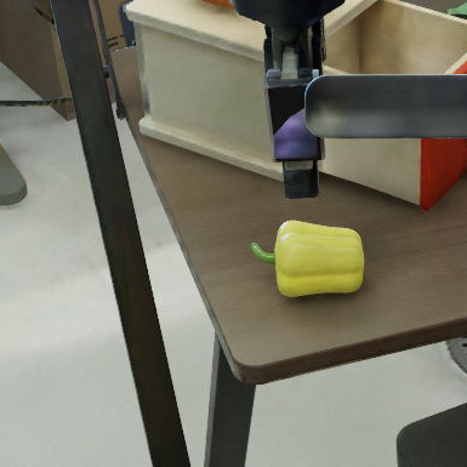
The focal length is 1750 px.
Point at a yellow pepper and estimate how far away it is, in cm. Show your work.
Pixel: (315, 250)
Edges: (262, 261), (363, 252)
Size in the image = sqrt((363 - 262)**2 + (261 - 252)**2) = 101 px
Actual size ~ 6.8 cm
Depth = focal length * actual size / size in the image = 1750 * 6.8 / 101 = 117.8 cm
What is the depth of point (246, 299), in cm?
117.2
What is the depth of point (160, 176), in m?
1.31
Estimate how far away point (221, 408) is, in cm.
126.7
